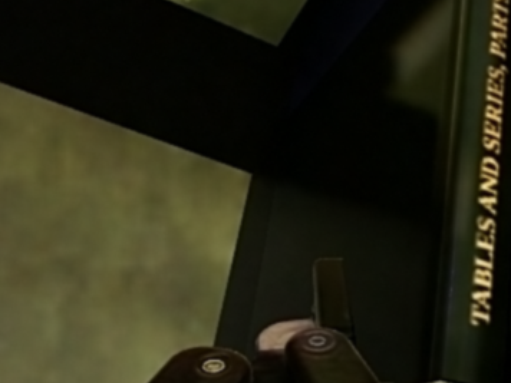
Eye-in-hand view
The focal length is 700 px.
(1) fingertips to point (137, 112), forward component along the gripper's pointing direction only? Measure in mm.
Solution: Approximately 385 mm.
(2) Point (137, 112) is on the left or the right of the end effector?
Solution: Left.
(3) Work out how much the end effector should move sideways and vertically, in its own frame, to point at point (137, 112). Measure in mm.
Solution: Left by 150 mm, down by 39 mm.
